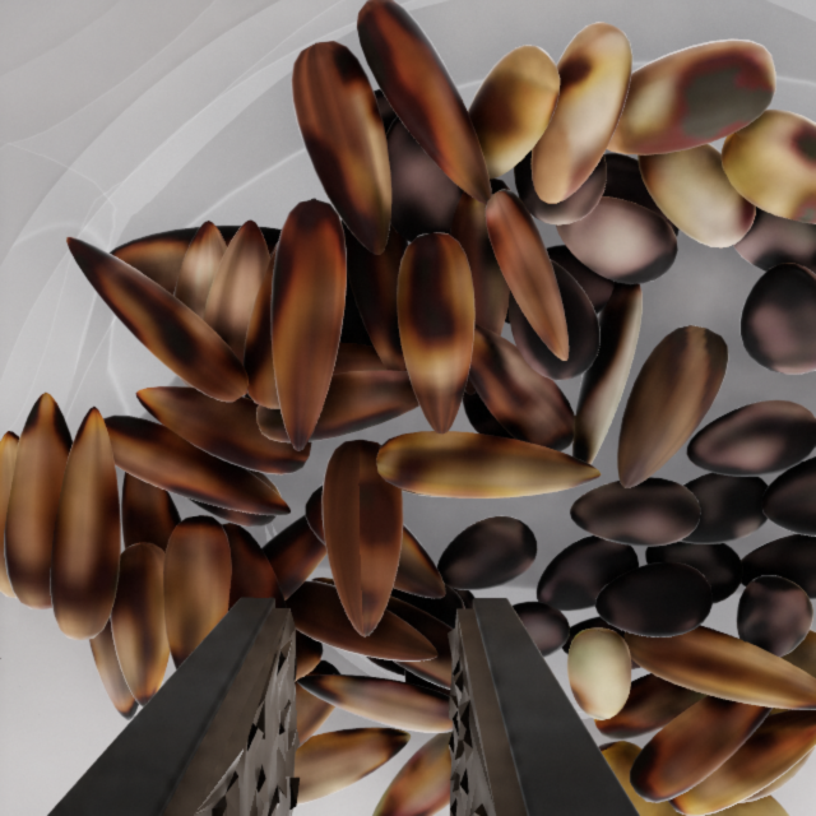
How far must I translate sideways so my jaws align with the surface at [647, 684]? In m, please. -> Right by 0.04 m.
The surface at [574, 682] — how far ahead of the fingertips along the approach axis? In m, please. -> About 0.02 m.
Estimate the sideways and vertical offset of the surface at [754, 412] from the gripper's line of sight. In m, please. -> Right by 0.05 m, then up by 0.03 m.
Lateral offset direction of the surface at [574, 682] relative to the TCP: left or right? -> Right.
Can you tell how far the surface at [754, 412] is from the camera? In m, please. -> About 0.10 m.
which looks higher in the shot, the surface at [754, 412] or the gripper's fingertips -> The surface at [754, 412].
